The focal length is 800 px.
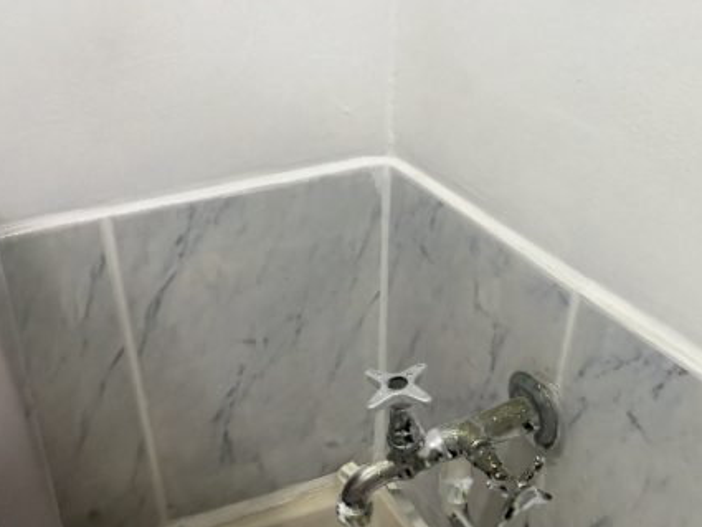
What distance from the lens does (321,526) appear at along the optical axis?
83.7 centimetres

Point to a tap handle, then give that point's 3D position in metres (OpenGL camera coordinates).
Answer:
(405, 389), at (0.033, -0.079, -0.501)

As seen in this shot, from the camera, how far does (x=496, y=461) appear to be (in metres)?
0.51

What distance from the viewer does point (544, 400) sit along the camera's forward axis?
1.783ft

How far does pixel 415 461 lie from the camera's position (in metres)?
0.52

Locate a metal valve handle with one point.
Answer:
(519, 491)

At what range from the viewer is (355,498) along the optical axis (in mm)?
521

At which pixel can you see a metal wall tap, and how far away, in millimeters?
(420, 455), 524 millimeters

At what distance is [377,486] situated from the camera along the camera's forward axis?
0.52 meters
